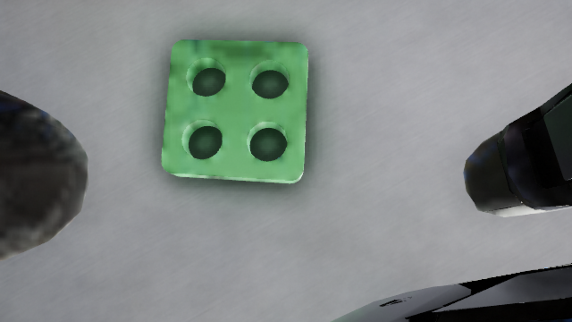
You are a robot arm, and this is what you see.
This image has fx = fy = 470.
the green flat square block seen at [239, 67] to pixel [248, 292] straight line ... 7.0 cm
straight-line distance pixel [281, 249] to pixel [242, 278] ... 1.5 cm
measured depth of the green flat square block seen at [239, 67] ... 14.6 cm
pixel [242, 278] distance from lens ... 14.8 cm
